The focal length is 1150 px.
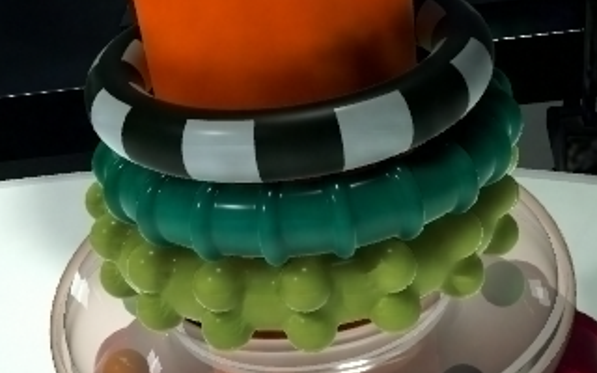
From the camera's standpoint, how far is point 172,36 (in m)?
0.152

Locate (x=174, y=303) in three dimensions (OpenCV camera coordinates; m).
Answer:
(-0.017, 0.016, 0.159)

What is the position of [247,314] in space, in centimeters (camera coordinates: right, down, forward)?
(-0.7, 1.7, 15.4)

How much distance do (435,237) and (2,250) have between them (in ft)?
0.895

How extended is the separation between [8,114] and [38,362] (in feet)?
0.931

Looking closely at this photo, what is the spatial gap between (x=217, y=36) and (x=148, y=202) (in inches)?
0.96

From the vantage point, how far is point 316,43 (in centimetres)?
14.8

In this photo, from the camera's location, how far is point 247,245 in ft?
0.489

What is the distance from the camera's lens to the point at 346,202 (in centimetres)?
14.5

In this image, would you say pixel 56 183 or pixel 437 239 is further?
pixel 56 183

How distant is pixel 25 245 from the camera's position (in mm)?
402

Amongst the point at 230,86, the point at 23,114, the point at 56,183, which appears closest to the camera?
the point at 230,86

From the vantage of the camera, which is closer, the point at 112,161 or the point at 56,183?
the point at 112,161

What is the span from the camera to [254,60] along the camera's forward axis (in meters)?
0.148

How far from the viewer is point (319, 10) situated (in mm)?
146

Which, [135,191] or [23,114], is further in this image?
[23,114]

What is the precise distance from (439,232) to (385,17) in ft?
0.098

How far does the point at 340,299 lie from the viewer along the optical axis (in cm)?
15.2

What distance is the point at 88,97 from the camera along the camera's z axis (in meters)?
0.161

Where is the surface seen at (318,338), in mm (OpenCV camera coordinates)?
(3, 20, 152)

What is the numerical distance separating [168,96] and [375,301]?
0.132ft

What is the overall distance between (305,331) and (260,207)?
18mm

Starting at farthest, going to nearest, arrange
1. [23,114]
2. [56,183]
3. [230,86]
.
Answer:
[23,114] > [56,183] > [230,86]
